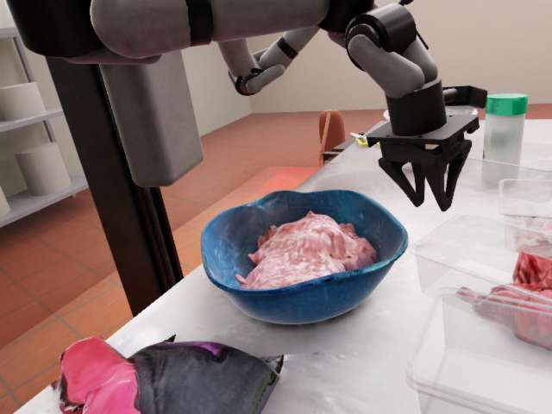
What's the range from the camera to pixel (x=391, y=115)?
About 17.4 inches
What's the range from the camera to the blue plastic bowl at (x=316, y=303)?
About 17.2 inches
Determine whether pixel (x=429, y=111) is located at a distance greater than 40 inches from the camera. True or false?
False
what depth is pixel (x=151, y=404) at
About 14.3 inches
